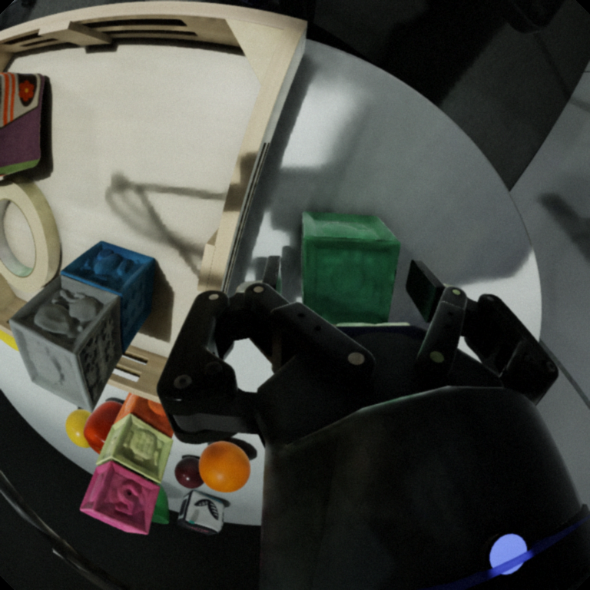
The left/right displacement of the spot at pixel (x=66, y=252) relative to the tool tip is 232 millimeters to the left.
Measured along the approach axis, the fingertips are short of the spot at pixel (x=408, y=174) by 30 millimeters.
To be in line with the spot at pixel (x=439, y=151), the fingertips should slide 68 millimeters to the right.
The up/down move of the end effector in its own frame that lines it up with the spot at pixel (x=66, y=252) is 6 millimeters up.
